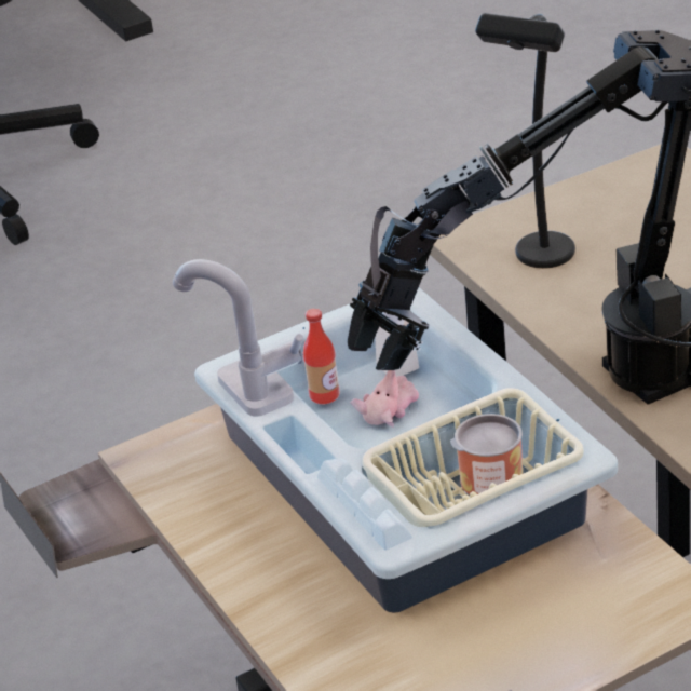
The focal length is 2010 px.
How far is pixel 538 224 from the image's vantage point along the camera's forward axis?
2.398 m

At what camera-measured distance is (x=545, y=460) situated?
77.74 inches

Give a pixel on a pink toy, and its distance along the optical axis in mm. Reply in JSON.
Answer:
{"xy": [387, 390], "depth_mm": 2082}

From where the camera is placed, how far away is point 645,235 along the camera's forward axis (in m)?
2.094

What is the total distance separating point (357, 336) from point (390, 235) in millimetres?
118

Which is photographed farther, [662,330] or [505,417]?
[662,330]

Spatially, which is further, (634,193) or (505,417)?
(634,193)

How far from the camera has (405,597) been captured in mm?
1887

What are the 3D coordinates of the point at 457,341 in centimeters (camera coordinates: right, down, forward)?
(11.7, -0.4, 209.9)

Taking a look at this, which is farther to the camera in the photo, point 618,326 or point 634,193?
point 634,193

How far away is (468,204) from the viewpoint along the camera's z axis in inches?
78.54

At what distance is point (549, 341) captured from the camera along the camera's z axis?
227.4 centimetres

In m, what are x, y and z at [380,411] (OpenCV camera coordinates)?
(0.036, 0.068, 2.073)

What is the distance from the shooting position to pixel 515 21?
6.976 feet

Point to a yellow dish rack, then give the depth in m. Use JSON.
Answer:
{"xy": [375, 466], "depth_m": 1.933}

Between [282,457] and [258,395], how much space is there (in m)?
0.086

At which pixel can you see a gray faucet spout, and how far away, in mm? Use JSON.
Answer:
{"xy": [195, 268], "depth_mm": 1972}

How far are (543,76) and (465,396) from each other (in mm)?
402

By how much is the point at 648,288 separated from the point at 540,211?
0.315m

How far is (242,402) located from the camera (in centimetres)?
203.5
